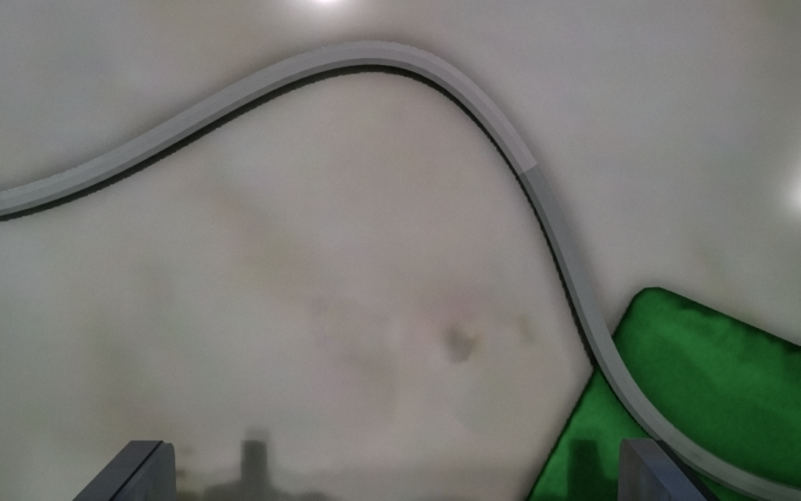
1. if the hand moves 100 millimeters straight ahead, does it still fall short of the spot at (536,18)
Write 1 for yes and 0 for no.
0
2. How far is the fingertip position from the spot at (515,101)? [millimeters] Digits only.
106
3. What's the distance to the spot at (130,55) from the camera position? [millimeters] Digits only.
206
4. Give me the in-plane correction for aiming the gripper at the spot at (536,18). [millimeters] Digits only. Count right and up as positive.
38, 102
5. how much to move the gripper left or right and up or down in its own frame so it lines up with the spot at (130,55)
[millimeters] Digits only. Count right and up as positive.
-74, 91
